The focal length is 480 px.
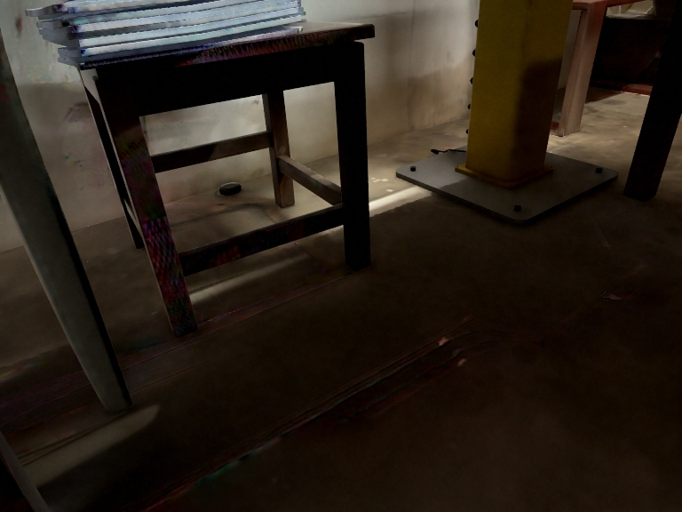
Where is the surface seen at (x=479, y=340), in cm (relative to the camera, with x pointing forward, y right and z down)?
(77.7, 22.7, 13.8)

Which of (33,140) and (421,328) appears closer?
(33,140)

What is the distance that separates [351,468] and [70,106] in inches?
39.51

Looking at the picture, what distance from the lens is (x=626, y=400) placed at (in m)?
0.659

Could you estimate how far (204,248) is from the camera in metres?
0.793

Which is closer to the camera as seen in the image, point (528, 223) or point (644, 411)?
point (644, 411)

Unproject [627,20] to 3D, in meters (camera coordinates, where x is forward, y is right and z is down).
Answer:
(2.073, 1.245, -1.025)

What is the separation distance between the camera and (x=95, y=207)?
1206mm

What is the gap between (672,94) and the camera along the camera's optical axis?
1046 mm

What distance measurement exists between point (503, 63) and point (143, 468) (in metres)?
1.107

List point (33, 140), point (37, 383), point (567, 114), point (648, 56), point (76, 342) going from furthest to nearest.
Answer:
point (648, 56)
point (567, 114)
point (37, 383)
point (76, 342)
point (33, 140)

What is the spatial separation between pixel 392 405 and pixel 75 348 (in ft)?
1.420

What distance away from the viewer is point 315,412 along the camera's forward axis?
2.196ft

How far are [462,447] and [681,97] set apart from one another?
0.956 metres

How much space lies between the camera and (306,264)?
1.005m

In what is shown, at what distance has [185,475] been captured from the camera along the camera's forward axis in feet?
1.951

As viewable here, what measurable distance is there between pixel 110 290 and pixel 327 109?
2.843ft

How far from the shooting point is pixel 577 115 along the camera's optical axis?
5.292 ft

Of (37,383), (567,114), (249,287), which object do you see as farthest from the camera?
(567,114)

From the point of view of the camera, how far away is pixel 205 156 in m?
1.084

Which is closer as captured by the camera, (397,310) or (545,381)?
(545,381)

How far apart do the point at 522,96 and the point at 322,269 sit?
64.2 cm

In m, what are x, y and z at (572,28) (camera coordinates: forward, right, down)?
(2.090, 1.014, -0.995)
